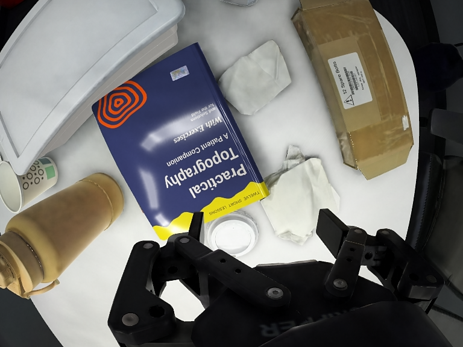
In the direction the gripper is pointing, how far off is the tan water bottle at column 62, row 234?
About 26 mm

Do the fingers need to come up or go down in the wrist cam's view to aim at the white napkin at column 260, row 74?
Up

Moving forward 80 mm along where it's aimed, does the hand stay short of the brown cardboard box at column 357, row 51?
Yep

